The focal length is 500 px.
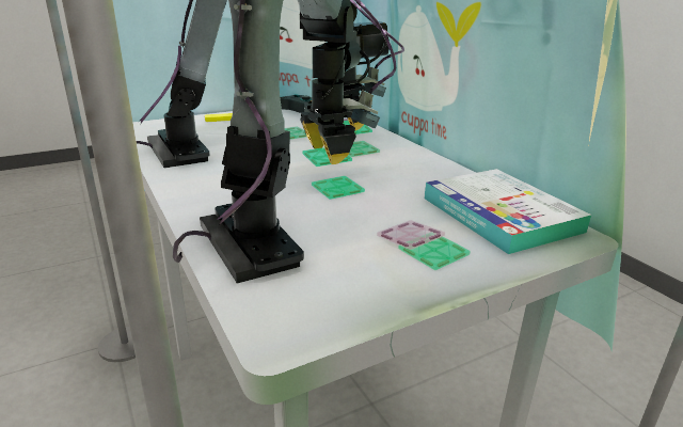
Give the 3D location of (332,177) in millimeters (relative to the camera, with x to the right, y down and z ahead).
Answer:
(-18, -70, 983)

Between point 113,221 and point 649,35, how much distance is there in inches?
81.25

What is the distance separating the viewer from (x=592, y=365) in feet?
5.180

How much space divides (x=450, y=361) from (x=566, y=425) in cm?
36.0

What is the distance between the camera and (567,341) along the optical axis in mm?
1681

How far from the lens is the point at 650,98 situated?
6.050 feet

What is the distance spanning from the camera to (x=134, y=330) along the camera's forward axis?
1.028 feet

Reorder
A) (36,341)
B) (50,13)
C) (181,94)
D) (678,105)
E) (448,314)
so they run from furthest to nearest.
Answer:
(678,105)
(36,341)
(50,13)
(181,94)
(448,314)

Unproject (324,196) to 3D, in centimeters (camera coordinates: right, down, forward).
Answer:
(-3.0, -3.0, 90.1)

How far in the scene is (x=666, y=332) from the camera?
1.732 m

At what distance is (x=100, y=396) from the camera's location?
1426 millimetres

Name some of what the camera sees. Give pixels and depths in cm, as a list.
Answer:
- green magnetic tile (441, 250): 72.5 cm
- pink magnetic tile (400, 232): 76.5 cm

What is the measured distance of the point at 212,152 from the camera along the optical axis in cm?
110.3

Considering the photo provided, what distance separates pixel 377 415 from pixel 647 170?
54.60 inches

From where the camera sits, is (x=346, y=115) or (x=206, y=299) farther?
(x=346, y=115)

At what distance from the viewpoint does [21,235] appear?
224.9cm

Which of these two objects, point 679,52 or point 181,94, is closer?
point 181,94

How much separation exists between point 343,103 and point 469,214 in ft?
1.027
